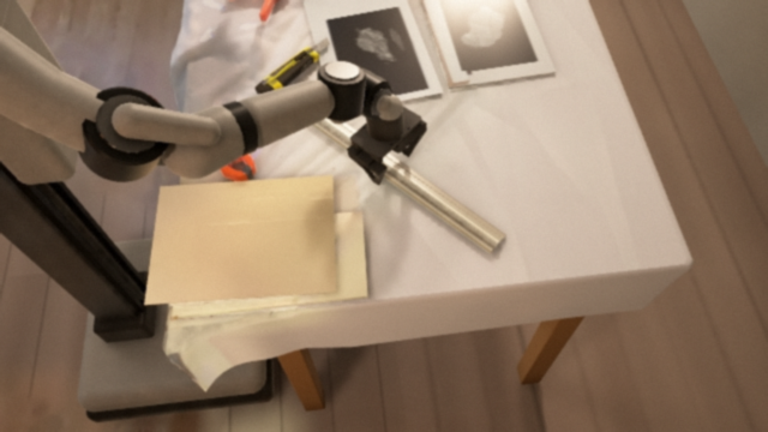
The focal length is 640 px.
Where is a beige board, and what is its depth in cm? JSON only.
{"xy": [241, 234], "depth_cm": 100.4}
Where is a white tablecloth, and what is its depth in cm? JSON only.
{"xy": [599, 203], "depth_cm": 103.4}
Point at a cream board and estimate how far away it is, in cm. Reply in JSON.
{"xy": [354, 287], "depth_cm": 96.0}
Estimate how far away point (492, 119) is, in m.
1.126
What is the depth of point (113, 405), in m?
1.597
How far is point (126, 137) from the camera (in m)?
0.649
